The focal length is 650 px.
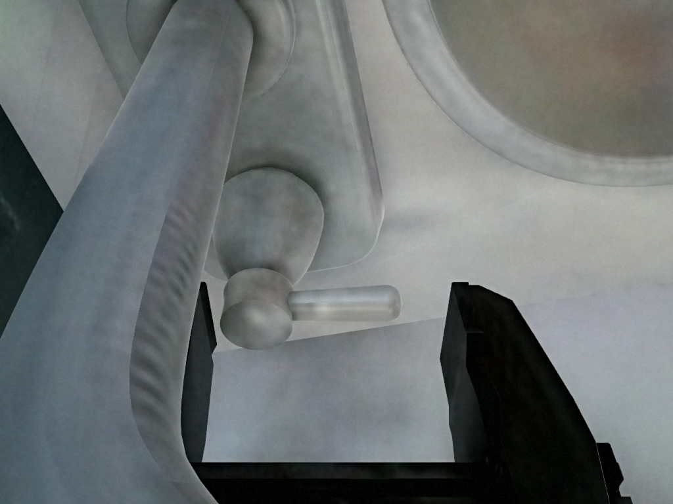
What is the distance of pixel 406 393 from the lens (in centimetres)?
20.8

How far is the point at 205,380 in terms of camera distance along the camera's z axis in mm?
133

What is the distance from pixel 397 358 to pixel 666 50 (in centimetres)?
13.1

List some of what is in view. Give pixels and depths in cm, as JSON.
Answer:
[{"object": "tap handle", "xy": [261, 315], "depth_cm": 14.1}]

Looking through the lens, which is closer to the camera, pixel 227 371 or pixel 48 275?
pixel 48 275

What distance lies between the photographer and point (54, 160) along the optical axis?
0.186m

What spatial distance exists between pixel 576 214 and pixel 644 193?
0.068 feet

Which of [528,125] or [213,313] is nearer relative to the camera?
[528,125]

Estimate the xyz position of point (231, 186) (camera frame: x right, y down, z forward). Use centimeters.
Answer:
(-2.7, -1.7, 16.4)

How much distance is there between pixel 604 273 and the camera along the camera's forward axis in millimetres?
217

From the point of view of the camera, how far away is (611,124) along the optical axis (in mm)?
195

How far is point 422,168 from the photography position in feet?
0.621

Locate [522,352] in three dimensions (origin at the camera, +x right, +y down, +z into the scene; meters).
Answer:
(0.034, 0.018, 0.118)

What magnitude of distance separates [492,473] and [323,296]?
5.6cm

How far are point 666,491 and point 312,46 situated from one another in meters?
0.144

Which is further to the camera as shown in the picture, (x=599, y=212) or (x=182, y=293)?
(x=599, y=212)

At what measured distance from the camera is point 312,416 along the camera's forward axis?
0.683ft

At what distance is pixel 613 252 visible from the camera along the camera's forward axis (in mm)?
211
